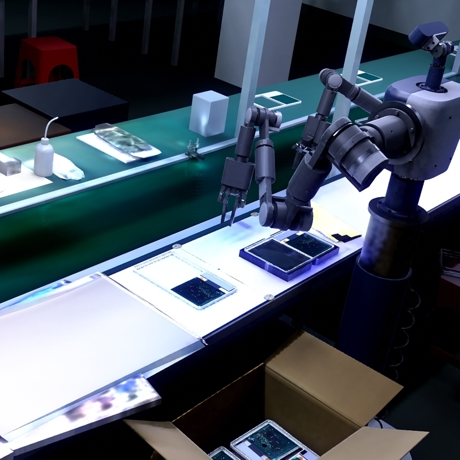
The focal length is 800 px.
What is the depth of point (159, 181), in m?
2.930
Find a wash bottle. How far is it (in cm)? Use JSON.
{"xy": [43, 160], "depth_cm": 276.7}
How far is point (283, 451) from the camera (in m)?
2.274
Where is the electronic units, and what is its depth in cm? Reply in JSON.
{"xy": [305, 454], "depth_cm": 226.4}
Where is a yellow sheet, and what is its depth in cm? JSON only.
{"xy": [325, 226], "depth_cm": 276.1}
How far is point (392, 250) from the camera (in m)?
2.431
